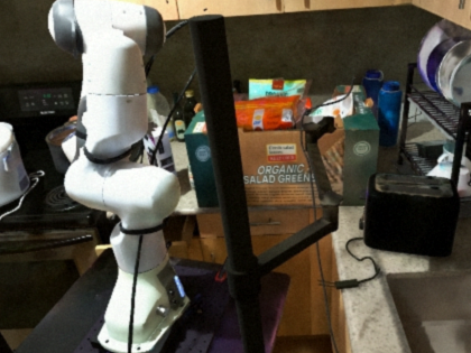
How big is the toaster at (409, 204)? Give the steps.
Physical size ≈ 22.3 cm
Opposite edges: (405, 253), (412, 174)
Size in the image = √((412 − 405)² + (253 − 174)²) = 79 px
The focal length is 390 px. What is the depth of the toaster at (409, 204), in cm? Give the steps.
Distance = focal length × physical size / size in the image = 390 × 22.3 / 79 = 110.1 cm
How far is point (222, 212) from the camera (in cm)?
45.9
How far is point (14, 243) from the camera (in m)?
1.332
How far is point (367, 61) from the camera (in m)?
1.724
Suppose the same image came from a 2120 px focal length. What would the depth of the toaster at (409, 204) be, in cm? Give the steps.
Distance = focal length × physical size / size in the image = 2120 × 22.3 / 79 = 598.4 cm
